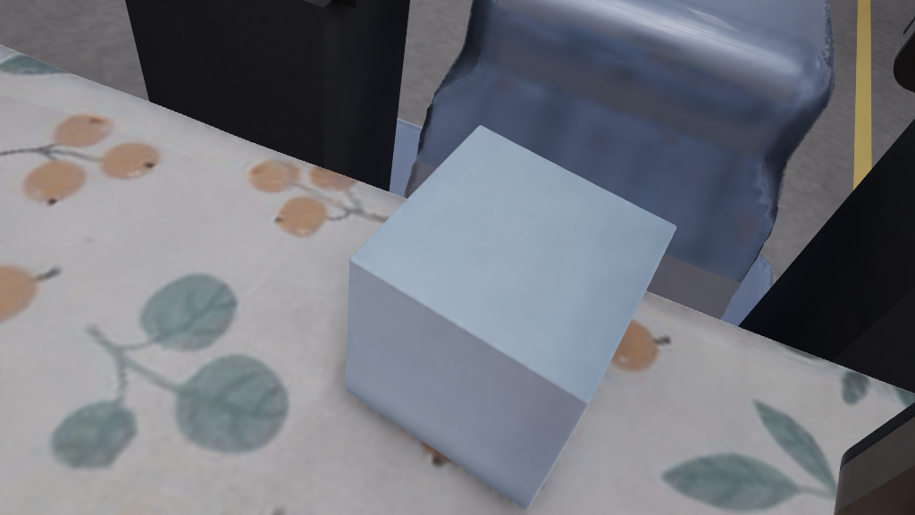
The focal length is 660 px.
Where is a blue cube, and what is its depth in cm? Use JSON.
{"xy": [472, 283], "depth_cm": 16.9}
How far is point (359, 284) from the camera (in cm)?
17.2
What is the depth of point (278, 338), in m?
0.228
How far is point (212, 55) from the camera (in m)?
0.427
